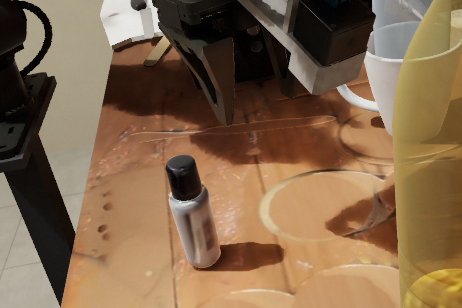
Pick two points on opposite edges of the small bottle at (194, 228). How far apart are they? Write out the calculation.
Actual size ≈ 2.7 cm
Edge pixels: (179, 233), (214, 222)
Size in pixels = √((214 − 179)² + (233 − 222)²) = 37 px
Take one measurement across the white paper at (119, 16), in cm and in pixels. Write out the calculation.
Actual size ≈ 6.4 cm
Edge pixels: (102, 22), (139, 11)
Size in pixels = √((139 − 102)² + (22 − 11)²) = 39 px
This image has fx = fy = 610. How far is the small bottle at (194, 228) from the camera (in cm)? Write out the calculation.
Distance from the camera = focal length × actual size ÷ size in pixels = 610 × 2.7 ÷ 37 = 44.5 cm
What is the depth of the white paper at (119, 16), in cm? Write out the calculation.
Distance from the camera = focal length × actual size ÷ size in pixels = 610 × 6.4 ÷ 39 = 100.1 cm
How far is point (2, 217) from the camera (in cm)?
202.3
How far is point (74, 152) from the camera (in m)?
2.317
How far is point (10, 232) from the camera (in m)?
1.940
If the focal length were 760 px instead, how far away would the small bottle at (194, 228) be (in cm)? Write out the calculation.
Distance from the camera = focal length × actual size ÷ size in pixels = 760 × 2.7 ÷ 37 = 55.5 cm
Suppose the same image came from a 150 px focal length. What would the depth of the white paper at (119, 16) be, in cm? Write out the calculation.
Distance from the camera = focal length × actual size ÷ size in pixels = 150 × 6.4 ÷ 39 = 24.6 cm
